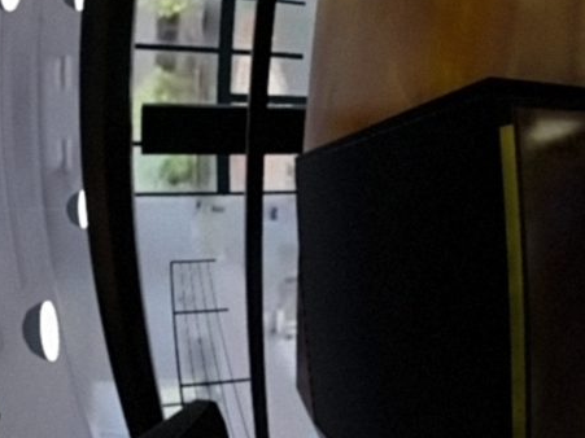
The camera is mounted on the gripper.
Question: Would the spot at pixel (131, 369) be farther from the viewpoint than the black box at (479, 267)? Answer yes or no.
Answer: yes

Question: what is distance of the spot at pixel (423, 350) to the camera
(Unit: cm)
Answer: ~19.6 centimetres

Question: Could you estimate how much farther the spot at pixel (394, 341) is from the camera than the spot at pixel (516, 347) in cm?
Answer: ~7.9 centimetres

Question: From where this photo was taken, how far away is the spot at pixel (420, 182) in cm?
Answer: ~18.9 centimetres

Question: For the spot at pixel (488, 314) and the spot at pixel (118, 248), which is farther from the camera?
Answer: the spot at pixel (118, 248)

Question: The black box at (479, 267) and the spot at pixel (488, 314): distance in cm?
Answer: ~1.6 centimetres

